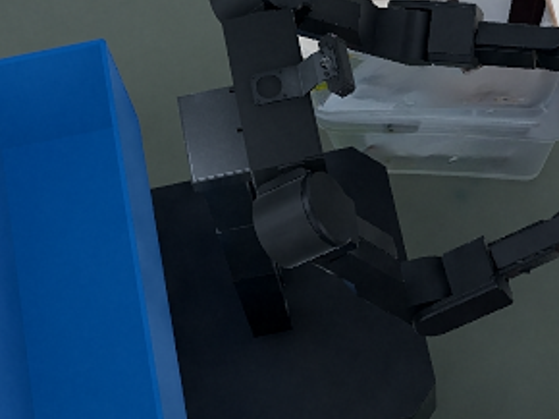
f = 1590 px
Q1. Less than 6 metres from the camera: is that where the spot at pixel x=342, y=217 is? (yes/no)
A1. yes

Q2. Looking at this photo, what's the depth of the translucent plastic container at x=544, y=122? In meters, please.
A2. 3.31 metres.

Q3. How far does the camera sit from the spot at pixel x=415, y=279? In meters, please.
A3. I'd estimate 2.62 metres.

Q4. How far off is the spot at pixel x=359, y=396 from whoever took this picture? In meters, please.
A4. Maybe 3.21 metres.

